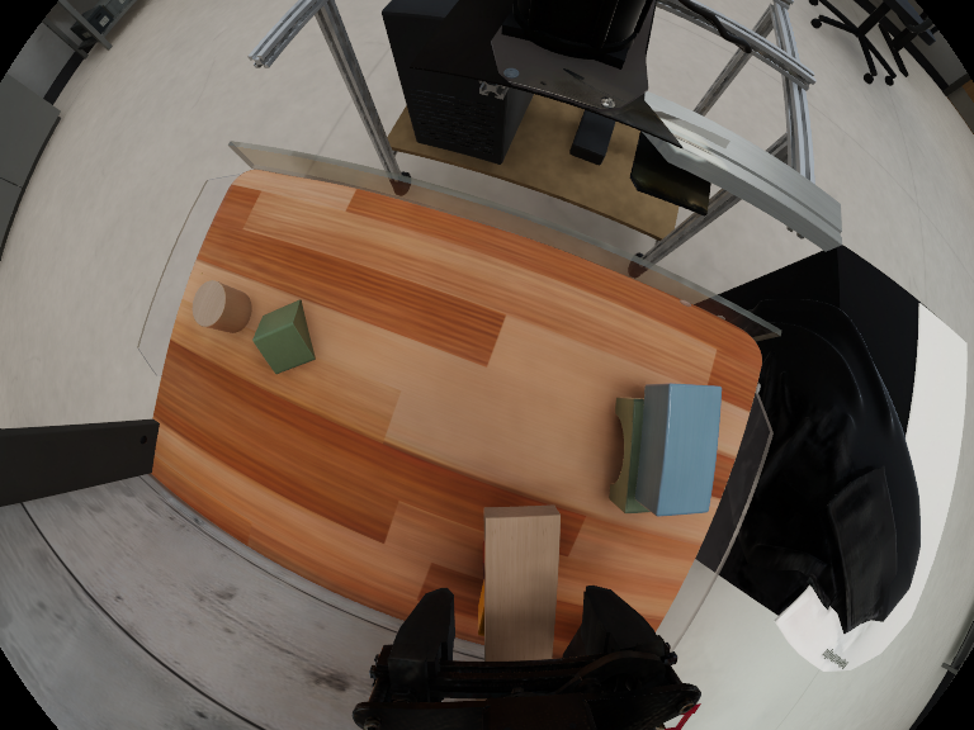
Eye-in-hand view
Please tell me if, in the camera image, the end effector must shift up or down to be aimed at the blue rectangular block located at (667, 473). Answer: Up.
Shift the hand to face the natural wood cylinder located at (208, 308): how much over and up or down? Answer: 0.177 m to the left and 0.138 m up.
With a tolerance of 0.03 m, is the gripper pointed at the green block located at (619, 494)? Answer: No.
Which side of the fingers is the blue rectangular block located at (667, 473) on, and how far over? Answer: 0.066 m to the right.
Could you work out how far sideways the hand needs to shift to line up with the green wooden roof block located at (293, 349)? Answer: 0.124 m to the left.
Along the approach direction, how far is the green block located at (619, 494) past the fingertips? Answer: Roughly 0.052 m.
fingertips to the spot at (392, 525), full move in tool frame pls Answer: 0.068 m to the left, 0.013 m up and 0.070 m forward.
